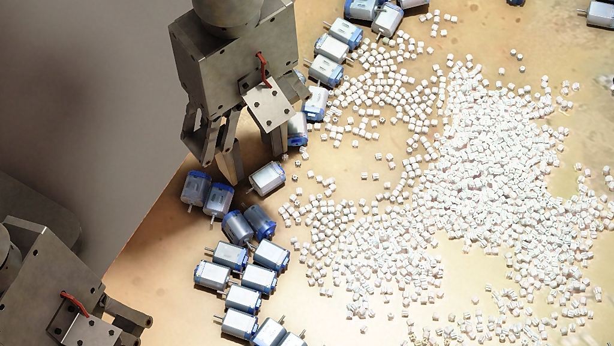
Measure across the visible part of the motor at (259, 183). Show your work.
Physical size ≈ 3.6 cm
Endpoints: (245, 193), (282, 168)
Apparent size = √((282 − 245)² + (193 − 168)²) = 45 px
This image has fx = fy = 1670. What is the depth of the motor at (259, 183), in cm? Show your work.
Distance = focal length × physical size / apparent size = 1670 × 3.6 / 45 = 133.6 cm
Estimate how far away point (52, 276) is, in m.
1.138
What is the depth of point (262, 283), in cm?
131.1
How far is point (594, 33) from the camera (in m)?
1.420
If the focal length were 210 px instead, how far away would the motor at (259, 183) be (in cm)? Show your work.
Distance = focal length × physical size / apparent size = 210 × 3.6 / 45 = 16.8 cm
